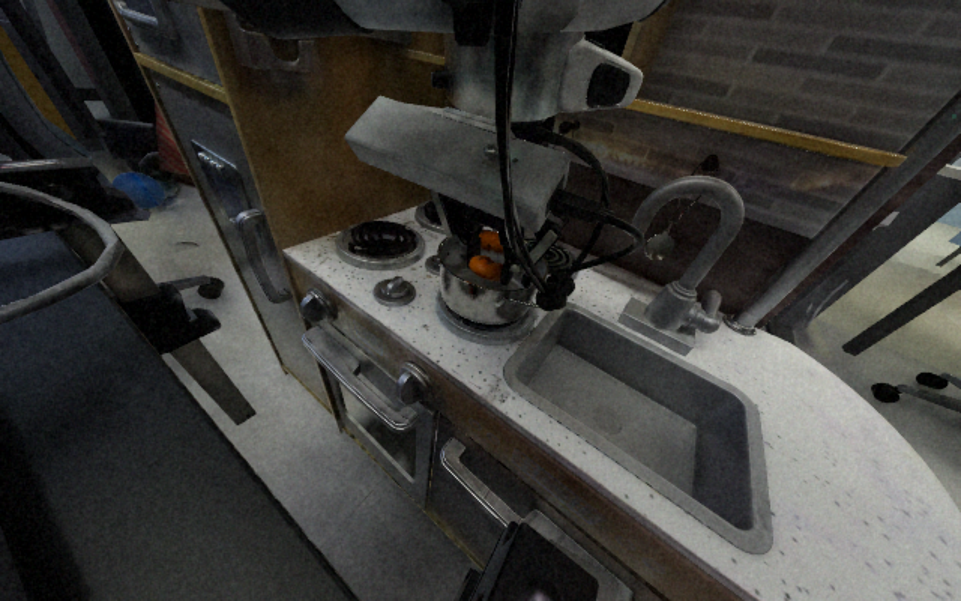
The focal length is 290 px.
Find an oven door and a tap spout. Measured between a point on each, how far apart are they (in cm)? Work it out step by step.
Oven door: pixel (413, 433), depth: about 47.5 cm
Tap spout: pixel (729, 217), depth: about 30.3 cm
Gap across the image: about 48.0 cm
Depth gap = 47.5 - 30.3 = 17.2 cm
Distance = sqrt(gap across the image^2 + depth gap^2) = sqrt(48.0^2 + 17.2^2) = 51.0 cm
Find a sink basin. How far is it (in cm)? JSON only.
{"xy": [565, 368], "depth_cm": 41.5}
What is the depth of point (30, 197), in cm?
12.6
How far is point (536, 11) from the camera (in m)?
0.091
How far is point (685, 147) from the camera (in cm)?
38.5
